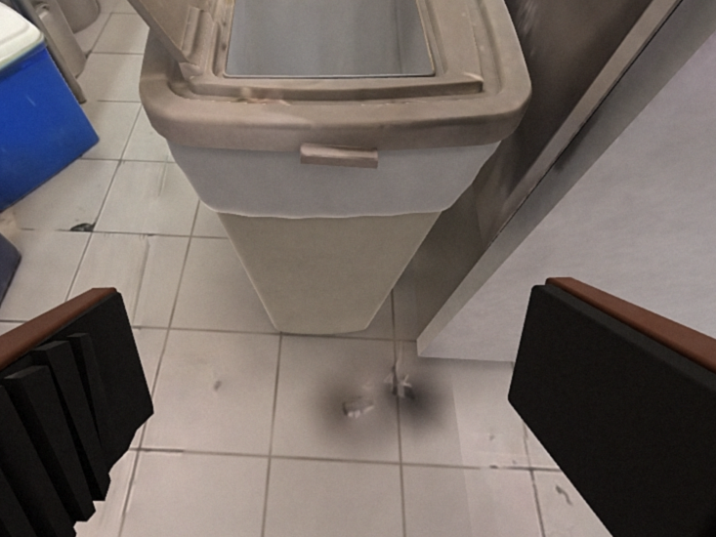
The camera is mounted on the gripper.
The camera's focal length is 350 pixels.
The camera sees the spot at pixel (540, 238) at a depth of 0.44 metres.
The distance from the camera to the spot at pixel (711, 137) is 0.33 metres.
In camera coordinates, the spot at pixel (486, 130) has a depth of 0.36 metres.
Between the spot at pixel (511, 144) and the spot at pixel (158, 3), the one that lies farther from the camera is the spot at pixel (511, 144).
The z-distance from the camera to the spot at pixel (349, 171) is 0.38 metres.
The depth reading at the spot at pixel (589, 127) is 0.36 metres.
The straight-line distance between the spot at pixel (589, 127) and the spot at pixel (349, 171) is 0.22 metres.
